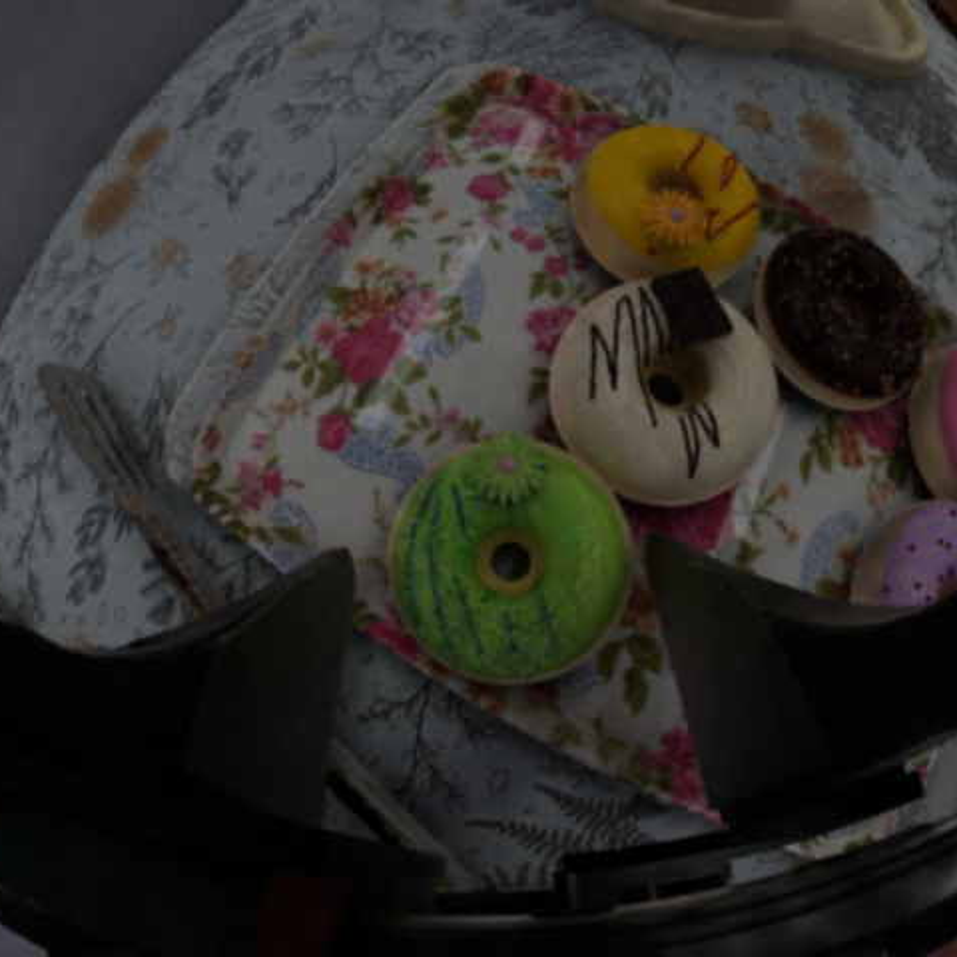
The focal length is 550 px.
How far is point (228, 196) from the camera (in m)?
0.20
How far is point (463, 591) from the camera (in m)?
0.14
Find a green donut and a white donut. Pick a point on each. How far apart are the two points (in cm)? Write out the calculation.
Green donut: pixel (453, 619), depth ≈ 13.9 cm
White donut: pixel (742, 403), depth ≈ 14.5 cm
Offset across the image ≈ 9.9 cm
Depth offset = 14.5 - 13.9 = 0.6 cm
Straight-line distance = sqrt(offset across the image^2 + depth offset^2) = sqrt(9.9^2 + 0.6^2) = 9.9 cm
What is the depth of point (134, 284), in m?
0.20
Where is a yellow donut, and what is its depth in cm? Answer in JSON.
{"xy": [629, 200], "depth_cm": 15.7}
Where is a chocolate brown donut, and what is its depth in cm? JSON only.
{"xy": [848, 276], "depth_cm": 15.6}
